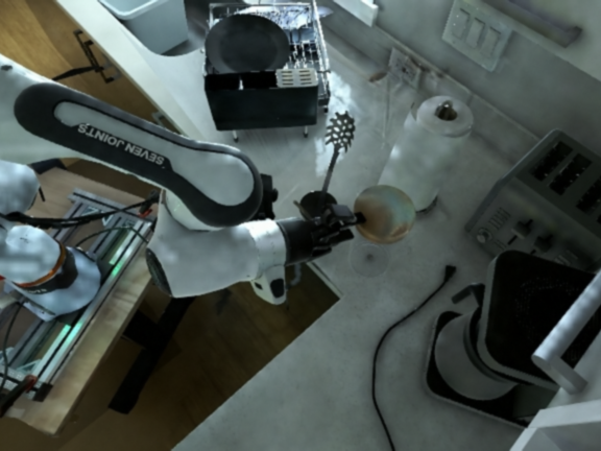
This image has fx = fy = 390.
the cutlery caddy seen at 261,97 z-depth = 950 millimeters
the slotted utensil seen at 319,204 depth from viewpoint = 834 millimeters
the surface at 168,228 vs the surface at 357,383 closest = the surface at 168,228
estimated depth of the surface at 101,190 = 1228 millimeters
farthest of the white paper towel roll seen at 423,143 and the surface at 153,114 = the surface at 153,114
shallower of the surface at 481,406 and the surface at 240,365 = the surface at 481,406
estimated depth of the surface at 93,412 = 1611 millimeters
